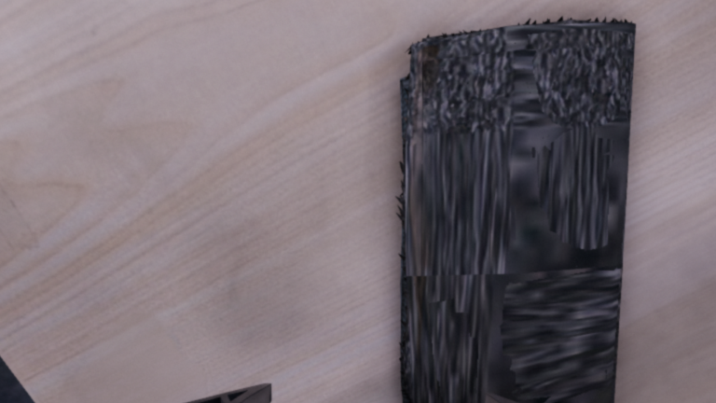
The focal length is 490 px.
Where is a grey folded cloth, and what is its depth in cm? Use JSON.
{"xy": [547, 218], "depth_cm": 15.4}
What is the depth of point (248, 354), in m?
0.174
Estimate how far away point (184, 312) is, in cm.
17.1
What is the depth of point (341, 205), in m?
0.164
